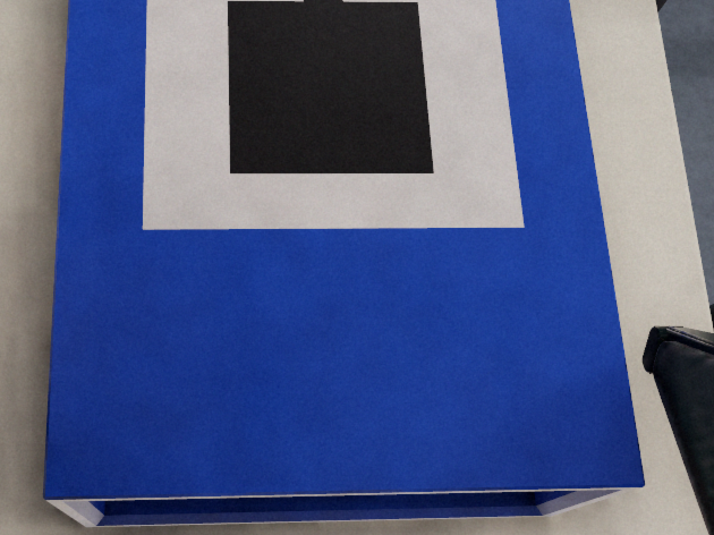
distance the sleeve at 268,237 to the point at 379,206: 0.014 meters
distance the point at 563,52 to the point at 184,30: 0.047 meters
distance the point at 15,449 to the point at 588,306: 0.077 meters
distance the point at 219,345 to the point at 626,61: 0.093 meters
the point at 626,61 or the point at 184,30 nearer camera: the point at 184,30
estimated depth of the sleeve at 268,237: 0.104 meters
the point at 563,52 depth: 0.119 meters
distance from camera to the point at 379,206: 0.107 meters
